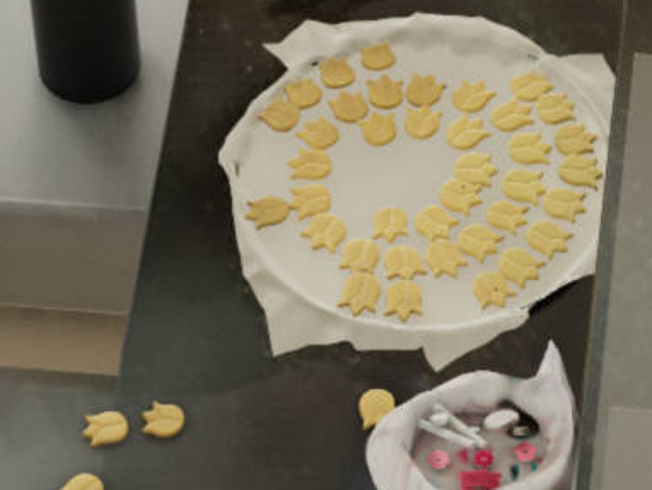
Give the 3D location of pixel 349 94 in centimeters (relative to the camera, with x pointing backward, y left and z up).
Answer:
(-455.5, -2.4, 15.9)

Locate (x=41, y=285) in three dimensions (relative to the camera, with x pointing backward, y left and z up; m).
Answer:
(-5.381, 0.355, -0.051)

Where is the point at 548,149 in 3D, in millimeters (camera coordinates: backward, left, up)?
(-4502, -234, 100)

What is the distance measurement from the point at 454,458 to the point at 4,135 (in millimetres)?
1289

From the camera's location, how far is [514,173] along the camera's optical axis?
176.48 inches

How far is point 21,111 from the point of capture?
536.1cm

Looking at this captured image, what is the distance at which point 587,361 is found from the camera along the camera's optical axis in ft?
13.35

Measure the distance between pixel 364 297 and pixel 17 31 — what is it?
3.890 feet

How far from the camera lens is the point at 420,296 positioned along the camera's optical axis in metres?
4.39

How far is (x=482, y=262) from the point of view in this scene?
4414mm

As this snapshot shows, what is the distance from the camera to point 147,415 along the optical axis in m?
4.31

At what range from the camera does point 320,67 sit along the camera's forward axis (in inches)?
180.42

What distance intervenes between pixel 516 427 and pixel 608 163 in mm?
275

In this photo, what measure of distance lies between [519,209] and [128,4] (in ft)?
3.18

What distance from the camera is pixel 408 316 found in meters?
4.37

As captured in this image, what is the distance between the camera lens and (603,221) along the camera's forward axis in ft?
13.69

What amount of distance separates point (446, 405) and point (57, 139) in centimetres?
122.9
